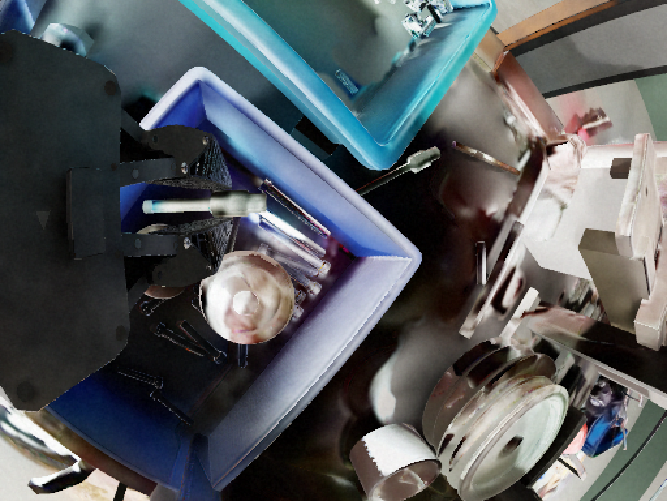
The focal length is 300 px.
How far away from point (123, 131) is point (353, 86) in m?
0.172

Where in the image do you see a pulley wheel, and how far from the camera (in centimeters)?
(515, 416), 20.4 centimeters

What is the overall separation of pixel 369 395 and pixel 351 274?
147mm

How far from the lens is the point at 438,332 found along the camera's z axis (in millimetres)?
307

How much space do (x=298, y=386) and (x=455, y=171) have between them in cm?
24.8

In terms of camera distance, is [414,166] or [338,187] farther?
[414,166]

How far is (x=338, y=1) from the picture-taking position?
0.178m

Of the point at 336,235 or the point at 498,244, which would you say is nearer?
the point at 336,235

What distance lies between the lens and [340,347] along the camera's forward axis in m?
0.203

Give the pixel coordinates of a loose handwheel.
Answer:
[253,298]

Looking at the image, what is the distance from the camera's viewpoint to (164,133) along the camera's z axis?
0.336 feet

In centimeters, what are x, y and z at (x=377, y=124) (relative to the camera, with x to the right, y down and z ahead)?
(3.0, -8.7, 19.5)

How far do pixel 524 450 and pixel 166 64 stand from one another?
55.2 centimetres

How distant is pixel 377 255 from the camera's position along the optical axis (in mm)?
239

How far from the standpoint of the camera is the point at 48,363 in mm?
41

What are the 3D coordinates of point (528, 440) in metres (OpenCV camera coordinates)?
(0.225, 0.219, 0.248)

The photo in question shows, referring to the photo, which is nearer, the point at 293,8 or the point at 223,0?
the point at 223,0

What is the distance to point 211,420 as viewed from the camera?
0.246 meters

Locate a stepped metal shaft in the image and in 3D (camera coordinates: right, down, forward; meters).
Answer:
[233,204], at (-0.064, -0.030, 0.184)

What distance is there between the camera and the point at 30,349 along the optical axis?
0.037 meters
